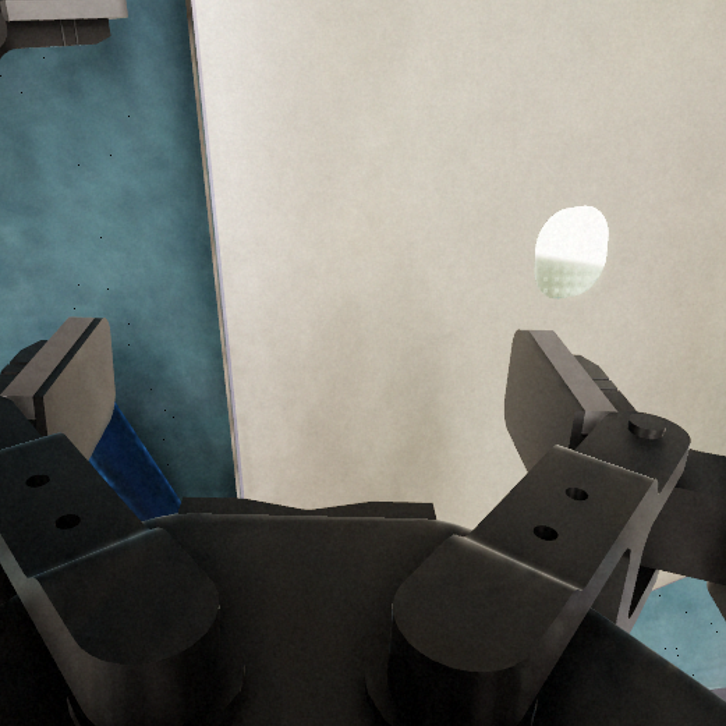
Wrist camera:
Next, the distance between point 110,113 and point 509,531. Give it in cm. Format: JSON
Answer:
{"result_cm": 24.0}
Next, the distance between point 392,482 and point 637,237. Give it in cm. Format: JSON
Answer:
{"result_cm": 11.1}
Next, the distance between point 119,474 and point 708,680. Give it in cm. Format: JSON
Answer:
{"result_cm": 29.9}
